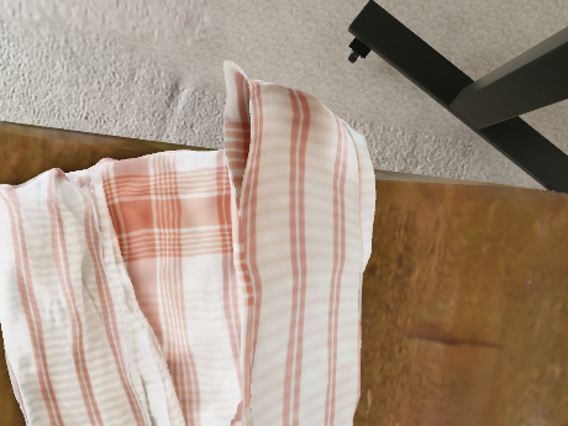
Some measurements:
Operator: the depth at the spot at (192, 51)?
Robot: 110.2 centimetres
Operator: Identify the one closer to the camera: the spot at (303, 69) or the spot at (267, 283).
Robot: the spot at (267, 283)
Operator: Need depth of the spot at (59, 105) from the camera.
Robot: 110.5 centimetres
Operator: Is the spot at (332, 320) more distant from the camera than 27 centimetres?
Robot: no
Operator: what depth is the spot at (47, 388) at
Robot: 31.5 centimetres
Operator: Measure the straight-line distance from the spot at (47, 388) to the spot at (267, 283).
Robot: 24.4 centimetres
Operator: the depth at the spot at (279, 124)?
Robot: 16.5 centimetres
